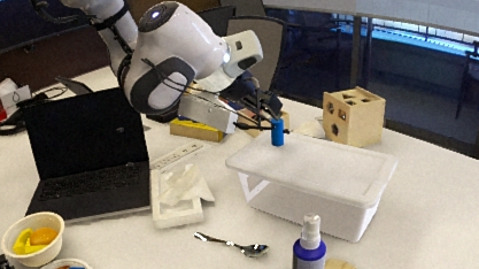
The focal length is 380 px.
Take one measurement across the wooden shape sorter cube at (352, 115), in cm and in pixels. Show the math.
True span ≈ 18.8 cm
Edge pixels: (322, 113), (383, 119)
Apparent span = √((383 - 322)² + (119 - 113)²) = 61 px
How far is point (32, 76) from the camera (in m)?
1.84
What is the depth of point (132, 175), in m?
0.98
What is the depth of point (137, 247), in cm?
76.1
